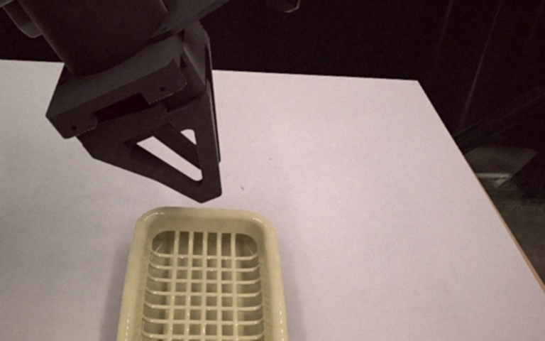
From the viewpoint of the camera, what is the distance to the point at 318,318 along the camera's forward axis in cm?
36.6

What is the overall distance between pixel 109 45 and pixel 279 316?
6.32 inches

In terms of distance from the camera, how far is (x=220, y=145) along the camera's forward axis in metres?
0.493

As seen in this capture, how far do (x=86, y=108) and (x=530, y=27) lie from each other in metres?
1.523

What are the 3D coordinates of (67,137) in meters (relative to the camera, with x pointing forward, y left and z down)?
(0.278, 0.093, -0.015)

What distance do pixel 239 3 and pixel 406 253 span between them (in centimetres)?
116.7

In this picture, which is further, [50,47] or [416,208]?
[50,47]

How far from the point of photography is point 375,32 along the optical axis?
148.8cm

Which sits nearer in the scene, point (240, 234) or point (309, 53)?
point (240, 234)

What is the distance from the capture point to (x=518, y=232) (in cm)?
147.7

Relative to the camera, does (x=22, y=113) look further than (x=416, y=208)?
Yes

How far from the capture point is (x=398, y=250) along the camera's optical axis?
42.2 centimetres

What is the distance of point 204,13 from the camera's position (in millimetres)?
282

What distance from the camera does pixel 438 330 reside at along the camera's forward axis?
0.371m

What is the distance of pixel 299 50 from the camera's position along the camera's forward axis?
1.543 meters

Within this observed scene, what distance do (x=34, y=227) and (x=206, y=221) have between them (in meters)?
0.114

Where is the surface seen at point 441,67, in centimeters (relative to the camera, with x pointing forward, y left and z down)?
(154.9, -42.7, -26.0)

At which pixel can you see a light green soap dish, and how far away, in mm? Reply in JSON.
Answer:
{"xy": [260, 226], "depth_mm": 377}
